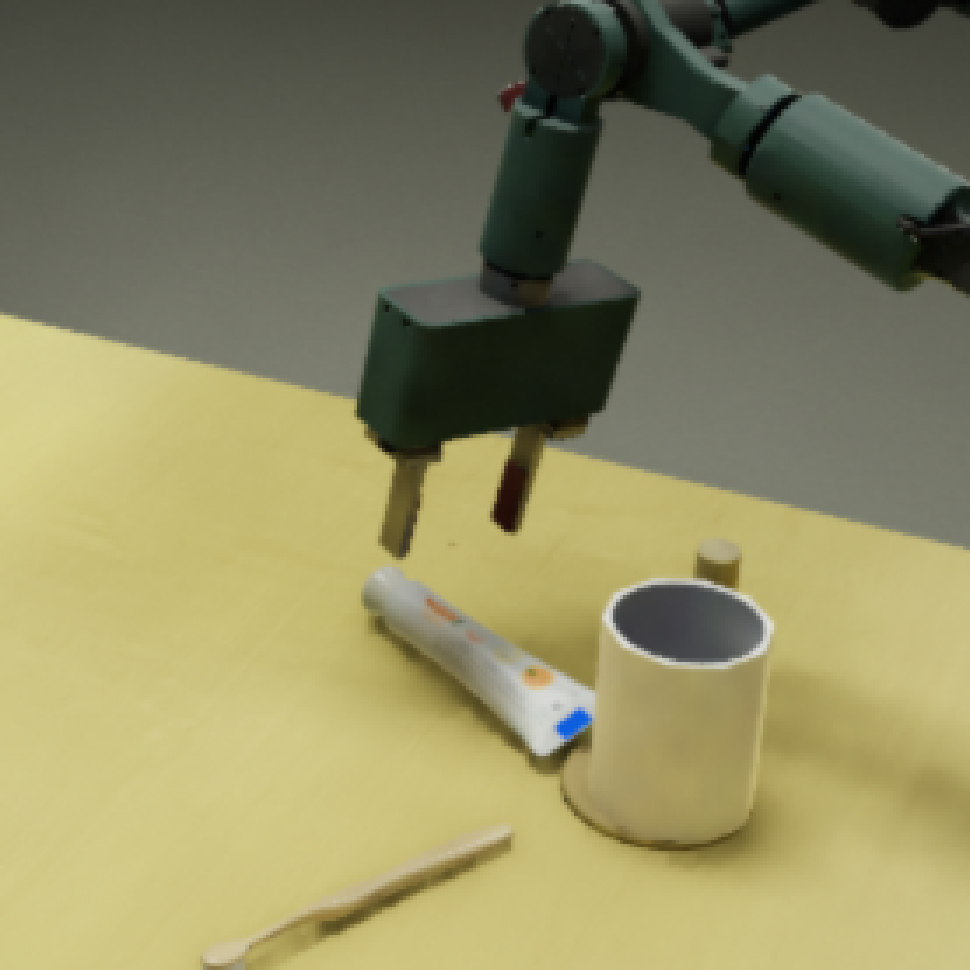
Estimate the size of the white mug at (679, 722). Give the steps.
Physical span: about 13.1 cm
Opposite edges: (670, 839), (691, 581)
Span in the image = sqrt((691 - 670)^2 + (839 - 581)^2) = 259 px
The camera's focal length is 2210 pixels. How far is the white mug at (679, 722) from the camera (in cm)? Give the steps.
Distance = focal length * physical span / span in the image = 2210 * 13.1 / 259 = 111.8 cm
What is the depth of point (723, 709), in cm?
107.6
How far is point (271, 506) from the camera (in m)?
1.44
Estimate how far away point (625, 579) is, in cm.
134.8
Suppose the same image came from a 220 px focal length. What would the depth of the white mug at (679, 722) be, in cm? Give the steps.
Distance = focal length * physical span / span in the image = 220 * 13.1 / 259 = 11.1 cm
